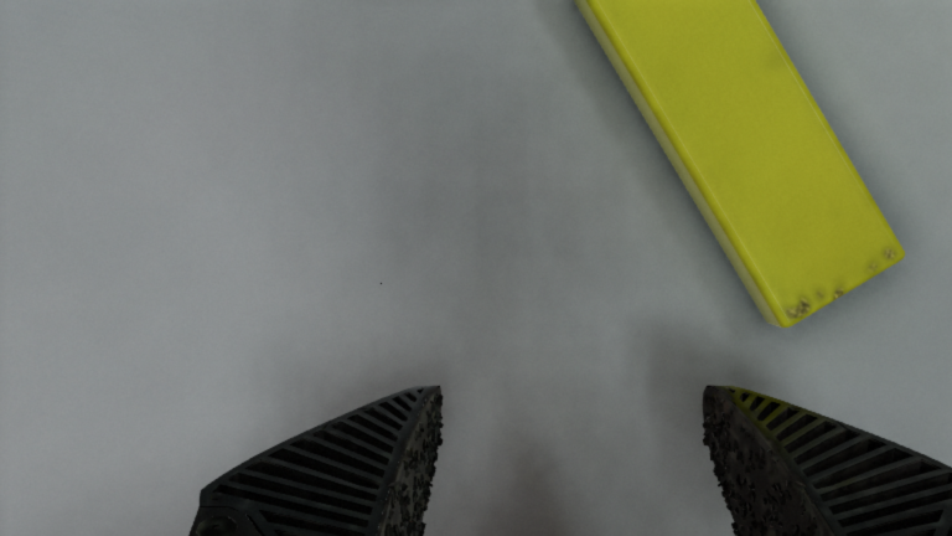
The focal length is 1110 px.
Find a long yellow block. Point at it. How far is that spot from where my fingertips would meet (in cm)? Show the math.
Where the fingertips would meet: at (568, 402), depth ≈ 19.9 cm
Long yellow block: at (786, 232), depth ≈ 23.2 cm
Forward = object depth − fingertip depth = 23.2 − 19.9 = 3.3 cm
Right of the fingertips ≈ 4.8 cm
Down from the fingertips ≈ -3.2 cm
Distance = √(forward² + right² + down²) = √(3.3² + 4.8² + (-3.2)²) = 6.6 cm
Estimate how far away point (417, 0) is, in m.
0.246
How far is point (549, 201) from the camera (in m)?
0.247
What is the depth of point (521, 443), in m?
0.249
